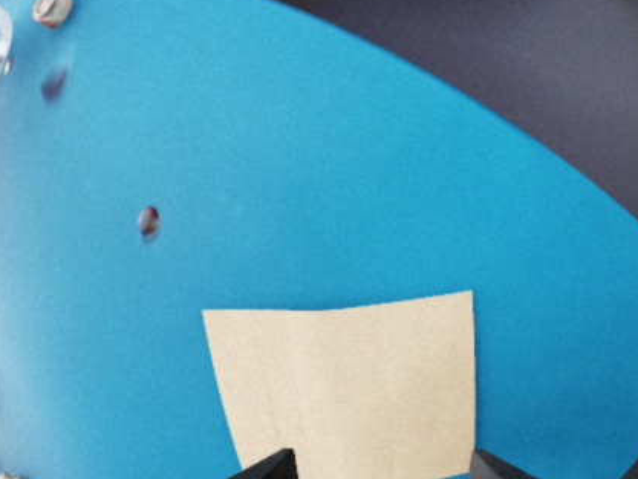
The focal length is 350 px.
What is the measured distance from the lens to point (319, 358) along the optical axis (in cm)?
12.1

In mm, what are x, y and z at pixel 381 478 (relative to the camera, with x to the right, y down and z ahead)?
(21, 99, 122)

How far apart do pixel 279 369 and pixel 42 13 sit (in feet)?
0.722

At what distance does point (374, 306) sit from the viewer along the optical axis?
0.388ft

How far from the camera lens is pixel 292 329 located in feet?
0.403

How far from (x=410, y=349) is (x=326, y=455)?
0.057 meters

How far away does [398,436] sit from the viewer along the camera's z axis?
0.397 feet

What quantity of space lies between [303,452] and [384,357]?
5.4cm

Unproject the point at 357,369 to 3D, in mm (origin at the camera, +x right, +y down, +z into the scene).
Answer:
(12, 46, 120)

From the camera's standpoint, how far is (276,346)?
0.125 metres

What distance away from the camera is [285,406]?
4.98 inches

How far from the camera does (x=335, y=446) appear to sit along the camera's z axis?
0.123 metres

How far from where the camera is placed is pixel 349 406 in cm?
12.1

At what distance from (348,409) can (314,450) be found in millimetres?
26

